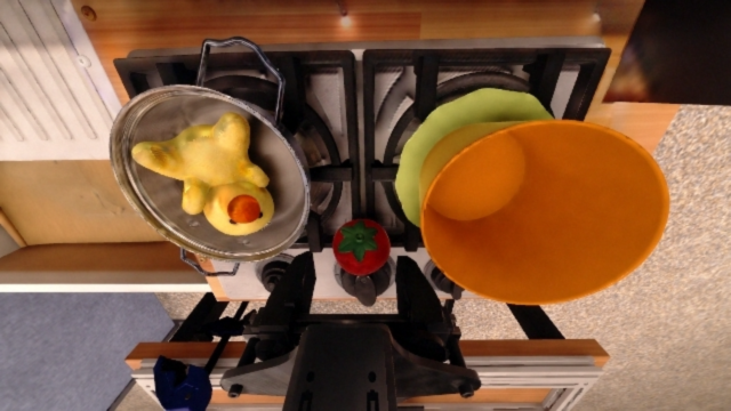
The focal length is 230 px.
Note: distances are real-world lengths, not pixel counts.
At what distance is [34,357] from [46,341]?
37mm

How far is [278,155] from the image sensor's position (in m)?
0.14

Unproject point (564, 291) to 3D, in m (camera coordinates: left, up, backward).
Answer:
(-0.088, -0.038, -0.100)

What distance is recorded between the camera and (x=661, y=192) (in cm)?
7.5

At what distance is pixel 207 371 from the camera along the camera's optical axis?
0.28 meters

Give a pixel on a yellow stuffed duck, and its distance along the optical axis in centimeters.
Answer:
(209, 172), 11.5 centimeters

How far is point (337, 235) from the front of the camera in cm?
15.5

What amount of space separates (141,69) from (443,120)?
172 millimetres

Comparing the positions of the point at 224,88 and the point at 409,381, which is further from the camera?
the point at 224,88

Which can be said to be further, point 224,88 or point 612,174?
point 224,88

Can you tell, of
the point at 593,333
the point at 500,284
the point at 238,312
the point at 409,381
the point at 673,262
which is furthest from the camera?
the point at 593,333

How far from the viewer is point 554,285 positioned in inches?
4.07

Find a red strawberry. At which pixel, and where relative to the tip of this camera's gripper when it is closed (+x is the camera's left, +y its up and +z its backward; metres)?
[364, 242], offset (-0.006, 0.017, -0.002)

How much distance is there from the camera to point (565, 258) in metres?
0.11

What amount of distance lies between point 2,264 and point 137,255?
16.1cm

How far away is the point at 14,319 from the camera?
580 millimetres

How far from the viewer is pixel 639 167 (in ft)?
0.25

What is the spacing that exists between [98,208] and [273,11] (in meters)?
0.37

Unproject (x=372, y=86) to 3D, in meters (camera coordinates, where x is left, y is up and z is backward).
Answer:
(-0.004, 0.069, -0.130)

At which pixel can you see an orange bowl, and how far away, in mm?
(478,178), 135 mm
